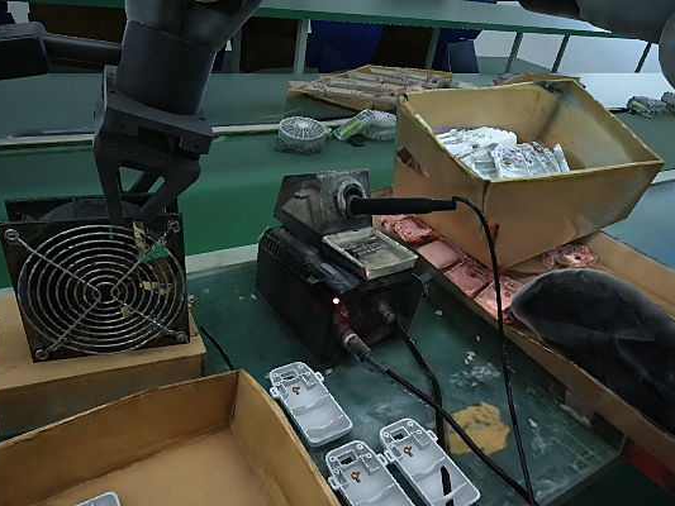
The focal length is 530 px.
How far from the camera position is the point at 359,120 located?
107.3cm

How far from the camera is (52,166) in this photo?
0.79 m

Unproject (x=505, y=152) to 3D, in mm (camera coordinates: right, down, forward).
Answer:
(220, -132, 690)

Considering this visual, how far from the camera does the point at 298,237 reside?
558 millimetres

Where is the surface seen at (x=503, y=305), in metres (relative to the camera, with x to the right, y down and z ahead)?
(0.204, 0.064, 0.649)

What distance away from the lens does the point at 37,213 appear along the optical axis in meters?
0.38

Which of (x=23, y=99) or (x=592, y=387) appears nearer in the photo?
(x=592, y=387)

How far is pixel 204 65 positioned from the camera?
0.34m

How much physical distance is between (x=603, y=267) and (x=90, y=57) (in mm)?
721

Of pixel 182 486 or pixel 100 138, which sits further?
pixel 182 486

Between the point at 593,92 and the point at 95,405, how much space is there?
197.3 cm

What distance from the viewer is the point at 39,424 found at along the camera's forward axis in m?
0.41

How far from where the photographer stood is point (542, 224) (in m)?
0.67

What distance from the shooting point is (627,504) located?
1.33 m

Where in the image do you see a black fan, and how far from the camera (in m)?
(51, 270), 0.390 m

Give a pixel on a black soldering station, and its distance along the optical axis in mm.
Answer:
(290, 285), 539 mm

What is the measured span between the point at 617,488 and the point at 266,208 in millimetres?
1214

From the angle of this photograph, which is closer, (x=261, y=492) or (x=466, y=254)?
(x=261, y=492)

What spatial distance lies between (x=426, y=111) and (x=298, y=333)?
37.6 centimetres
